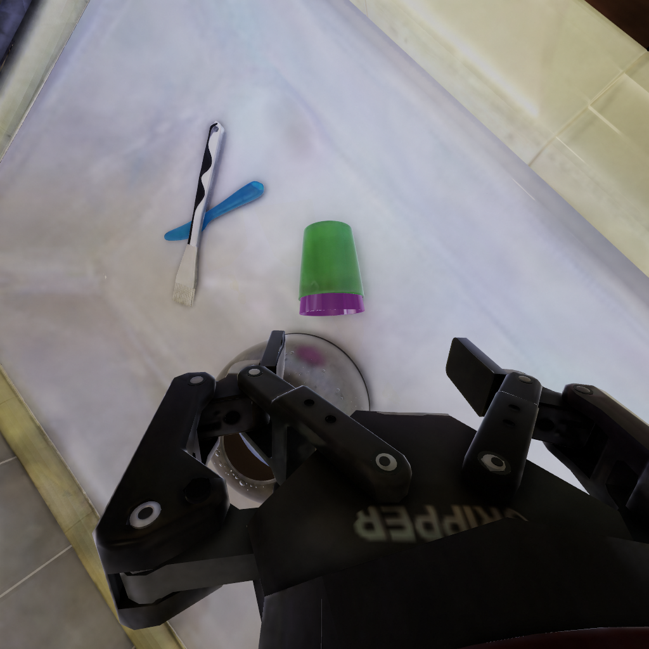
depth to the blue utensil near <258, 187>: 40.4 centimetres
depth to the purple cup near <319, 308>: 32.5 centimetres
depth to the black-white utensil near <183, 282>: 44.2 centimetres
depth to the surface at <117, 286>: 48.1 centimetres
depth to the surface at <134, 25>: 29.6 centimetres
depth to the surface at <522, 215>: 20.3 centimetres
